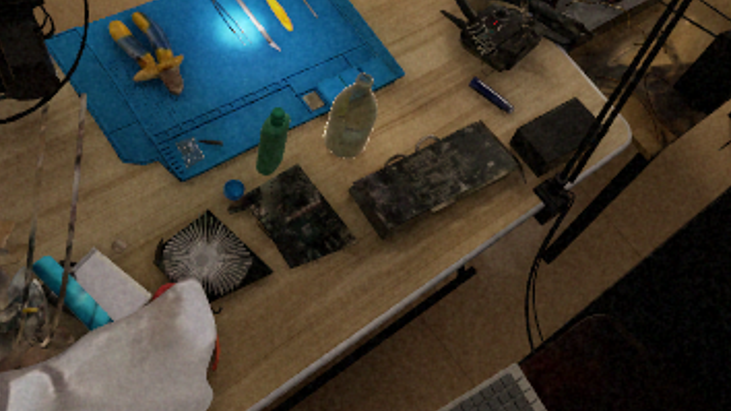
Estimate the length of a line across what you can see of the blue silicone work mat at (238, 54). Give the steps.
Real size ≈ 44.7 cm
Endpoints: (96, 121), (350, 2)
Apparent size = sqrt((350 - 96)^2 + (121 - 2)^2) = 280 px
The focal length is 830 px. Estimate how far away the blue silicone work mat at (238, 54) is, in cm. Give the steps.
Depth = focal length * real size / apparent size = 830 * 44.7 / 280 = 132.5 cm
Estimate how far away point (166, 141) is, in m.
1.194
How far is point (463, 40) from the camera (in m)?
1.431
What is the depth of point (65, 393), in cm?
93.8
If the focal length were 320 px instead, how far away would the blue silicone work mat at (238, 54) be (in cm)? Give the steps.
Depth = focal length * real size / apparent size = 320 * 44.7 / 280 = 51.1 cm
